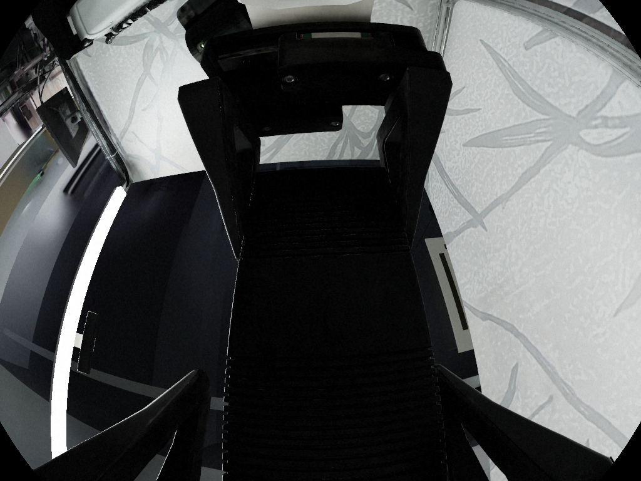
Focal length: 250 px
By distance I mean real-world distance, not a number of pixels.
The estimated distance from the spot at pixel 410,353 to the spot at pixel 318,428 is 3.6 centimeters.
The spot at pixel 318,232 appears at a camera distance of 9.9 centimeters.
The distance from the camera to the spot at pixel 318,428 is 5.9 centimeters.
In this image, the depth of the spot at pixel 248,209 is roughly 10.8 centimeters.
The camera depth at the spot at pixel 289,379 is 6.8 centimeters.
